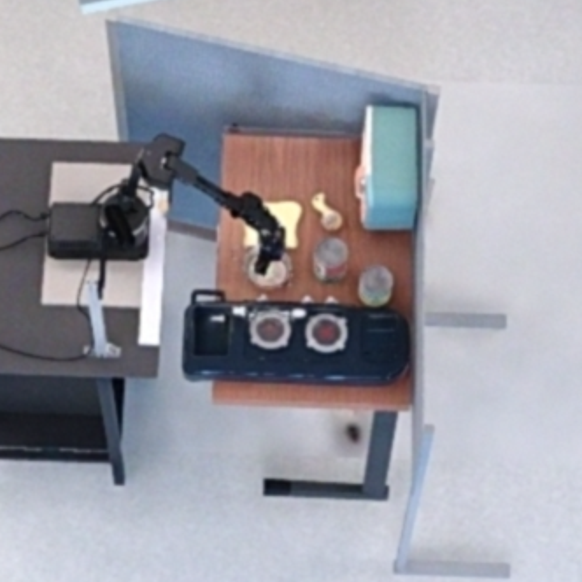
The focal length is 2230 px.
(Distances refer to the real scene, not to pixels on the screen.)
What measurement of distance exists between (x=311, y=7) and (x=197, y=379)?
1.517m

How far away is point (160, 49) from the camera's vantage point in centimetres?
463.4

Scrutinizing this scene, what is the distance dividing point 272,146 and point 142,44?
1.129ft

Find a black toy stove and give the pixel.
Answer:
(267, 335)

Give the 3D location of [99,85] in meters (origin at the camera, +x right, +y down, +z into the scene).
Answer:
(-0.478, -0.513, 5.548)

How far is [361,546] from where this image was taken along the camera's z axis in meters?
5.076

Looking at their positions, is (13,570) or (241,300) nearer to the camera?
(241,300)

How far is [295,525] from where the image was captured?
509.3 centimetres

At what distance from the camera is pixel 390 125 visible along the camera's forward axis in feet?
14.865

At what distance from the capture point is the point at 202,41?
4.557 meters

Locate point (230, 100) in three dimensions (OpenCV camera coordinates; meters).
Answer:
(-0.129, -0.406, 4.758)

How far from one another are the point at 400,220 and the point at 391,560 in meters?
0.918

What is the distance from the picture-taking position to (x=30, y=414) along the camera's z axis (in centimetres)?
500.1

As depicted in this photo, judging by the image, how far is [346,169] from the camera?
15.286ft

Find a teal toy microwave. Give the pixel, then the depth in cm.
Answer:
(393, 191), 447.1 cm

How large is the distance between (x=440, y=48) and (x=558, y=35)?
0.980ft

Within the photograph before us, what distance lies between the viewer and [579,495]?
5.136 meters
